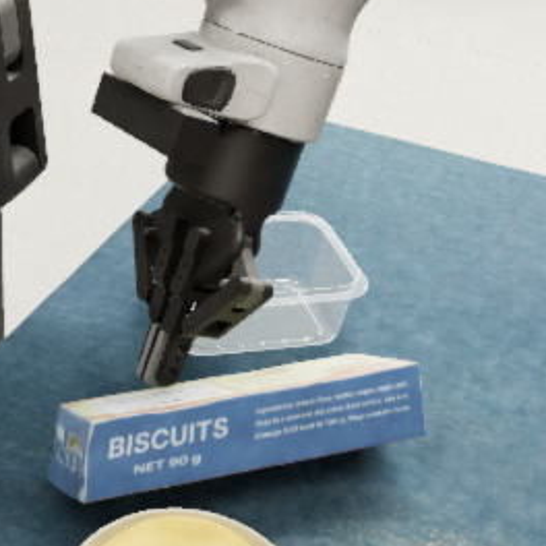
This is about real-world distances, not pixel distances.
dist the spot at pixel [120, 94] to the spot at pixel [172, 46]?
=> They're about 41 mm apart.
What distance is the spot at pixel [232, 381] from the camera at?
=> I'd estimate 772 mm.
What's the depth to the spot at pixel [391, 410]?
=> The spot at pixel [391, 410] sits about 747 mm away.
